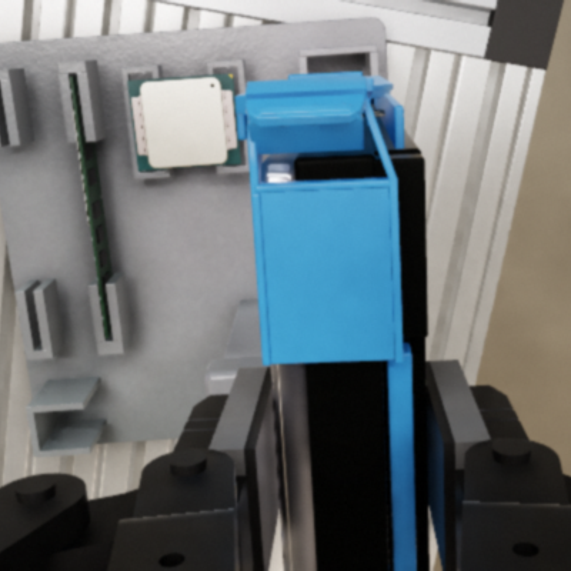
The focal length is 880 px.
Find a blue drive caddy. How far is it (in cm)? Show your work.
Pixel: (364, 204)
Endpoints: (259, 333), (428, 315)
Size in the image = sqrt((428 - 259)^2 + (333 - 315)^2) = 170 px
True size: about 2.5 cm
Distance from the camera = focal length * true size / size in the image = 880 * 2.5 / 170 = 12.9 cm
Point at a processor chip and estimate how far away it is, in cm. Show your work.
Pixel: (191, 127)
Endpoints: (181, 77), (187, 167)
Size in the image = sqrt((187 - 181)^2 + (167 - 77)^2) = 90 px
True size: about 4.4 cm
Distance from the camera = focal length * true size / size in the image = 880 * 4.4 / 90 = 43.0 cm
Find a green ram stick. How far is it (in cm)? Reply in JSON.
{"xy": [84, 154], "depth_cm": 43.8}
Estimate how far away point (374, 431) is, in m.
0.14
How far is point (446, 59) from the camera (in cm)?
45.6
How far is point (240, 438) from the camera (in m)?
0.12
